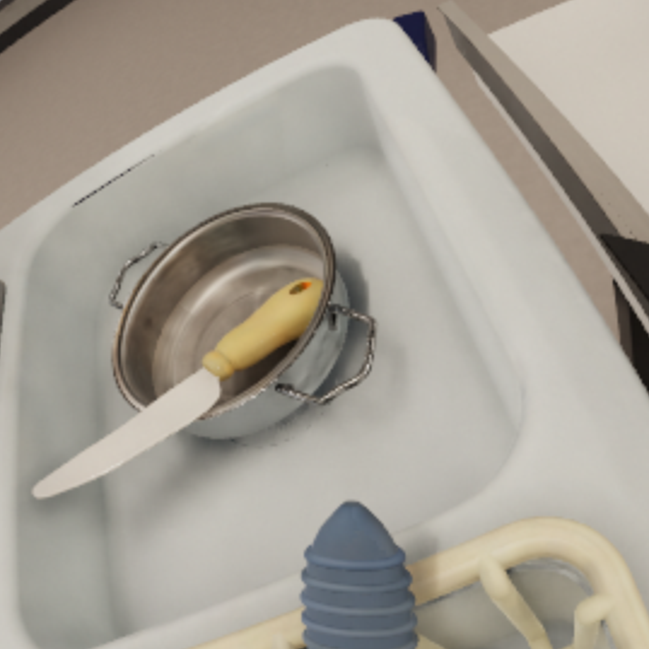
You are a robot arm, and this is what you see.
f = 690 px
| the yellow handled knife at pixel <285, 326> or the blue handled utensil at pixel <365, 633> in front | the blue handled utensil |
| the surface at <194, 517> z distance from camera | 0.25 meters |
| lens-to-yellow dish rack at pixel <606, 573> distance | 0.12 meters |
